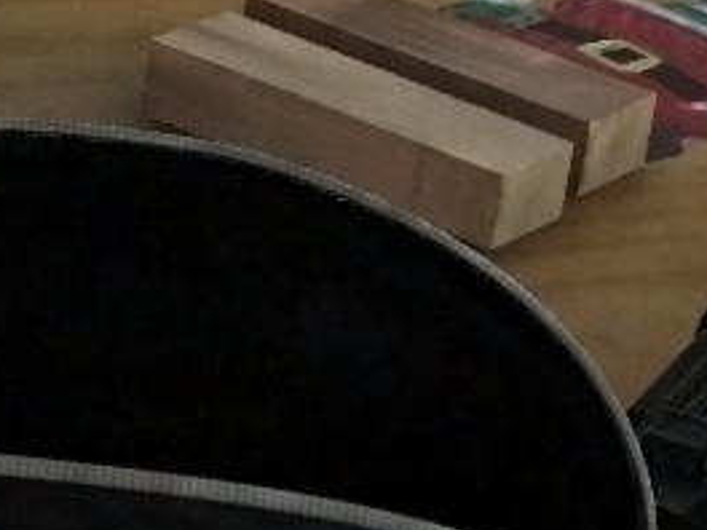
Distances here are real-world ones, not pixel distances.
Prompt: Work out how far the point at (309, 386) is from the point at (469, 365).
Response: 2.3 centimeters

Prompt: Can you tell how far the point at (694, 36) is from the camera?
Response: 98.6 centimeters

Prompt: More than 200 centimeters between the camera and the point at (330, 135)?
Response: No

Prompt: Distance of the point at (469, 365) from the lens?
Response: 69.4 centimeters

